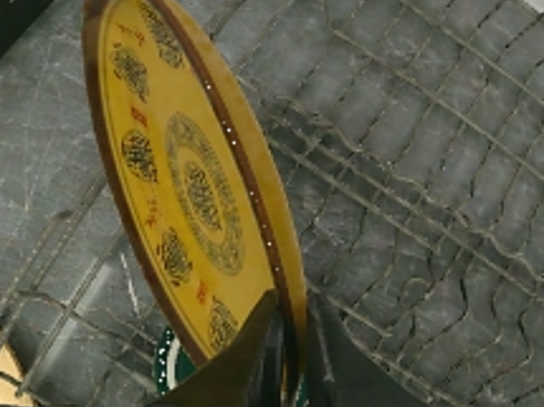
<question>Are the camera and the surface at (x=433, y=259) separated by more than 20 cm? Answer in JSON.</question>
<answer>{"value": true}</answer>
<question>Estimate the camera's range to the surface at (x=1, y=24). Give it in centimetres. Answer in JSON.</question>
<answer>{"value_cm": 36.8}</answer>
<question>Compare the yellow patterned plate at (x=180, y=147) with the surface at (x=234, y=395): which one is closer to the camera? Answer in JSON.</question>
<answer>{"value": "surface at (x=234, y=395)"}</answer>
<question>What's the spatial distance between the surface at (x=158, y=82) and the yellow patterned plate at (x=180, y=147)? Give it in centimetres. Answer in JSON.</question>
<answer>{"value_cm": 2.3}</answer>
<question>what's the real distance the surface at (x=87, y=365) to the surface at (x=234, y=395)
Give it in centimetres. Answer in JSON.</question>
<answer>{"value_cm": 32.1}</answer>
